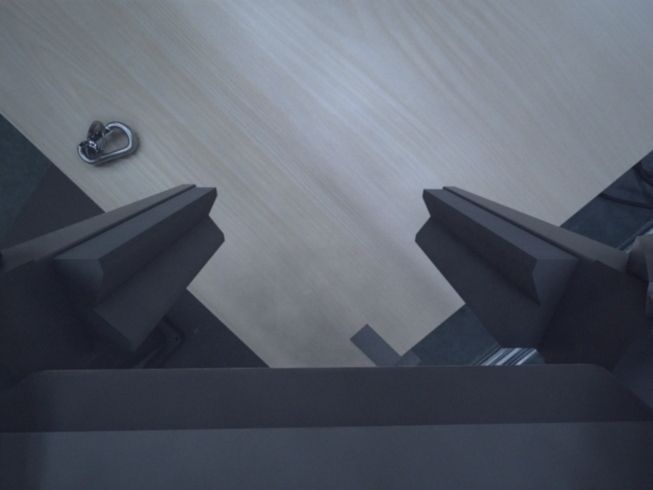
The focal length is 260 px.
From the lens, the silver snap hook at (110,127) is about 19.6 cm away.
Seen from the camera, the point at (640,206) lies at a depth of 69.6 cm.
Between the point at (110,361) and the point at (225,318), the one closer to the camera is the point at (225,318).
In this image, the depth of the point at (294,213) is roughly 20.4 cm.
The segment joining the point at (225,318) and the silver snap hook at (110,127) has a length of 17.2 cm.
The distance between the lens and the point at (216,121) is 19.8 cm.
